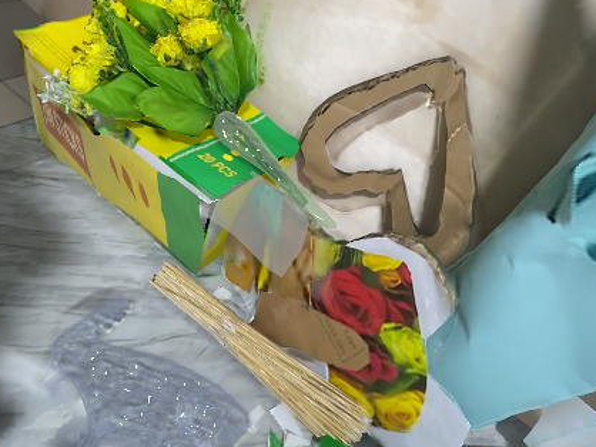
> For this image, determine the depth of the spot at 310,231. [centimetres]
~34.5 cm
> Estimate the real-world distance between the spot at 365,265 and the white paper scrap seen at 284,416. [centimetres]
~13.6 cm
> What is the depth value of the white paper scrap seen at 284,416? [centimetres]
~33.5 cm
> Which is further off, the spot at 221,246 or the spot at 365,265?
the spot at 221,246
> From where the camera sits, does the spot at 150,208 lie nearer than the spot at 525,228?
nope
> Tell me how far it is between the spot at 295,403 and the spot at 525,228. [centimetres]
~21.0 cm
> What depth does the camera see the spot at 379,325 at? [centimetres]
~31.6 cm
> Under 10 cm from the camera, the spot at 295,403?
nope
